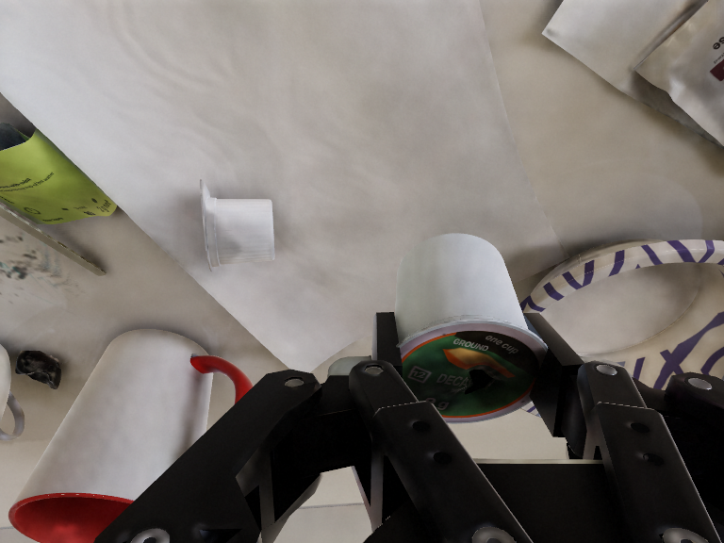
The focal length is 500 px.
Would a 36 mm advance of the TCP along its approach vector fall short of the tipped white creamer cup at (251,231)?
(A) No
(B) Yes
B
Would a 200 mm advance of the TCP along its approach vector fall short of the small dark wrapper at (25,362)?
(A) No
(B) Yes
A
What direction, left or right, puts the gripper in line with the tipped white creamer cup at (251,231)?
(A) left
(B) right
A
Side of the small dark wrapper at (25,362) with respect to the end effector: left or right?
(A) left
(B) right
A
